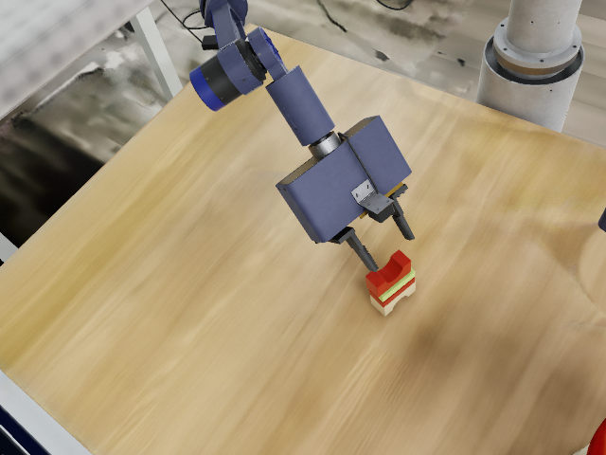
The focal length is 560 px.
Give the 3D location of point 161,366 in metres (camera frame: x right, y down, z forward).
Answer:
(-0.204, 0.200, 0.802)

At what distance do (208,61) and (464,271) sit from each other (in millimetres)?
463

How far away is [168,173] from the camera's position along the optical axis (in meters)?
1.005

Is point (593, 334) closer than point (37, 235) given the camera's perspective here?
Yes

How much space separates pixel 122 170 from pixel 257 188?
0.266 meters

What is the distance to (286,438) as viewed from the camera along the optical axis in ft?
2.368

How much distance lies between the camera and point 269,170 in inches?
38.37

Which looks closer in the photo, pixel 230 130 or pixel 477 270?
pixel 477 270

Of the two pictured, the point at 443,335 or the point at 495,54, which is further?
the point at 495,54

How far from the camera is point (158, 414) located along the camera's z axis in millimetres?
764

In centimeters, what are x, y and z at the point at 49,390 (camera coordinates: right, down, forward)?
(-36.7, 23.6, 80.8)

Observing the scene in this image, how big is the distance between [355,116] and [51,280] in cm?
59.3

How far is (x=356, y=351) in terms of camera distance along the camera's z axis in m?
0.772

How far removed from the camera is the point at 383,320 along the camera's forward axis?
791 mm

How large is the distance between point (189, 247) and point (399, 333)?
363 mm

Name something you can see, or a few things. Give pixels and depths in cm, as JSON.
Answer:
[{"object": "green rectangular block", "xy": [383, 299], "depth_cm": 75.0}, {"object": "red arch block", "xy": [401, 264], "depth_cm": 73.2}, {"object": "cream arch block", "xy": [406, 293], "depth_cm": 79.0}]

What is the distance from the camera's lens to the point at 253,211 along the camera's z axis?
3.051 ft

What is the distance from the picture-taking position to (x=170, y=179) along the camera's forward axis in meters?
0.996
